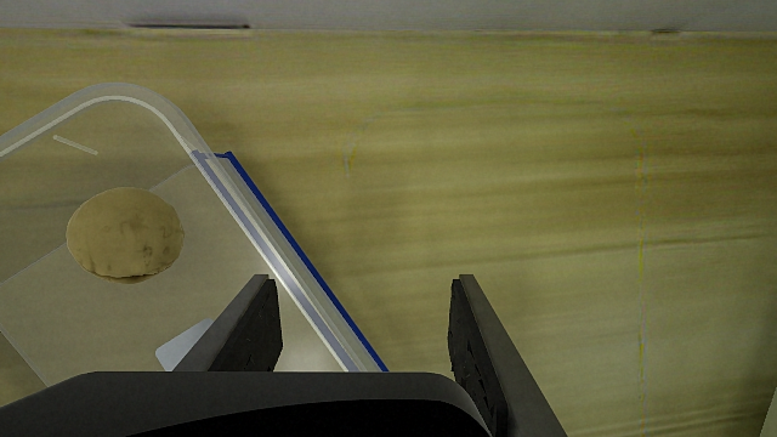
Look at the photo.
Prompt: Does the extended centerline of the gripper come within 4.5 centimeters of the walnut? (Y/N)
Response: N

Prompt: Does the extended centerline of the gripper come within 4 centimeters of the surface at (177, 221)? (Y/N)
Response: N

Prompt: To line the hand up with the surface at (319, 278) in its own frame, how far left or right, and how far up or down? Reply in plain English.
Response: It's 2.3 centimeters to the left and 1.7 centimeters down.

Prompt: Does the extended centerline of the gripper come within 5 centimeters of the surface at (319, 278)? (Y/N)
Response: Y

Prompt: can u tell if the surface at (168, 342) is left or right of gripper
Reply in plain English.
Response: Confirmed: left.

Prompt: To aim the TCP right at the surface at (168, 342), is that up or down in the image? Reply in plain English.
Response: Should be down.

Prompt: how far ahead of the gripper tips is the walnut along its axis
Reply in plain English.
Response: Estimated 3.3 centimeters.

